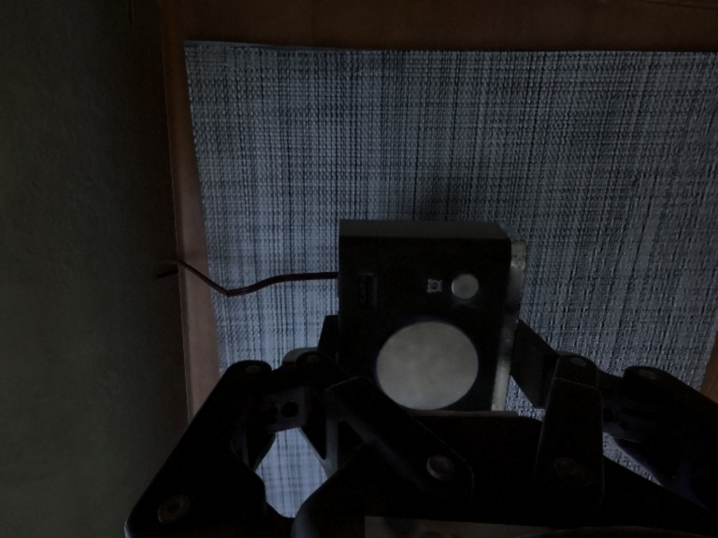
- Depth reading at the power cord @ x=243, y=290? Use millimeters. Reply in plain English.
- 192 mm or so.
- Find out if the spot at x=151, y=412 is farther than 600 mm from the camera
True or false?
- false
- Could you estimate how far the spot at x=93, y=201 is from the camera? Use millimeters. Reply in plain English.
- 257 mm.
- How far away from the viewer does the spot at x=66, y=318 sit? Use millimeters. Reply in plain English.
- The depth is 241 mm.
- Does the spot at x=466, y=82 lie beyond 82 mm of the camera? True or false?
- true
